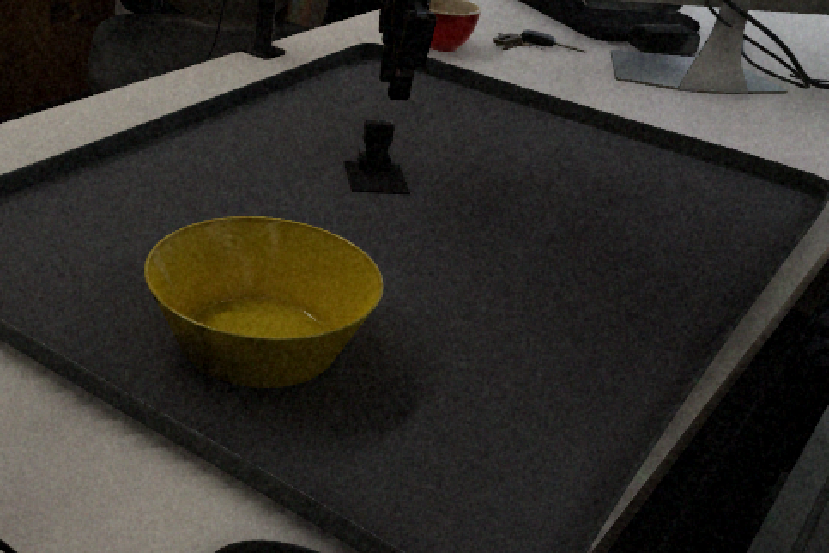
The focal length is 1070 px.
- Grasp planning: width of the yellow bowl at (304, 313)?
- 0.16 m.
- Who's closer to the camera, the yellow bowl at (304, 313) or the power brick?
- The yellow bowl.
- Work out which of the dark square plate and the keys at (510, 38) is closer to the camera.
- The dark square plate.
